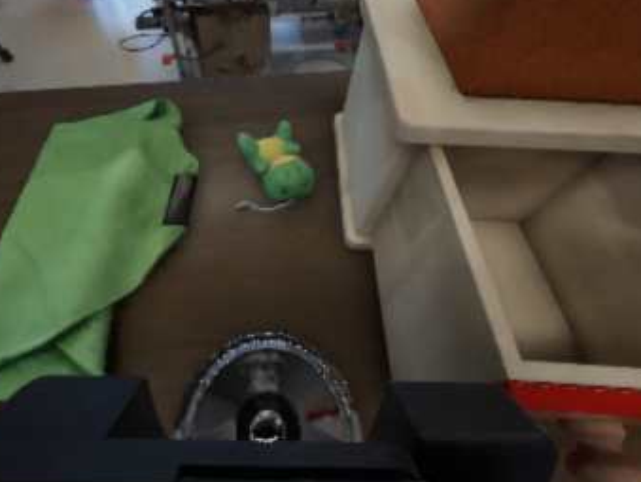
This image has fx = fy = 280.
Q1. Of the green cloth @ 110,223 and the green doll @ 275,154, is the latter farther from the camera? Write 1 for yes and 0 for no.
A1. 1

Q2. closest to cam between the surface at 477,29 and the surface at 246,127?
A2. surface at 477,29

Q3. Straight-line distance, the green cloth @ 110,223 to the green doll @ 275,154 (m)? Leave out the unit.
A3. 0.130

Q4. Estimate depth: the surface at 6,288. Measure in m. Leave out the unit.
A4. 0.142

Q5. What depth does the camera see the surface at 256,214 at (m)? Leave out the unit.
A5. 0.218

